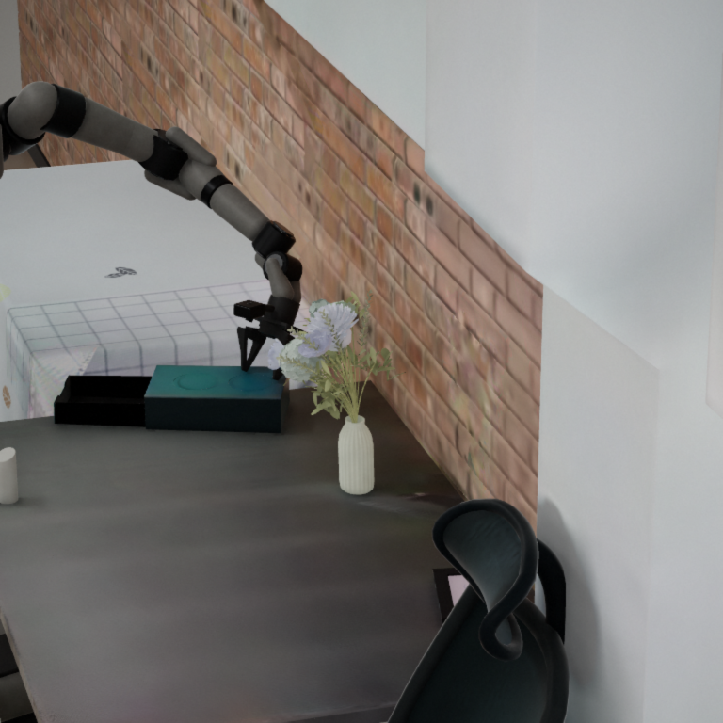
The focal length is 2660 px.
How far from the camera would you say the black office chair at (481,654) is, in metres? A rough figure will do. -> The depth at the black office chair at (481,654) is 3.6 metres.
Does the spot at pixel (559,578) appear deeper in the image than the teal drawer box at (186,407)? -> No.
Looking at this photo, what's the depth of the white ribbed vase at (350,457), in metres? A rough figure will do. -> The z-distance from the camera to the white ribbed vase at (350,457) is 4.5 metres.
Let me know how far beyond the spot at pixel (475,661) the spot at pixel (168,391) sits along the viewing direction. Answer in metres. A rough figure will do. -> Along the optical axis, the spot at pixel (168,391) is offset behind the spot at pixel (475,661) by 1.2 metres.
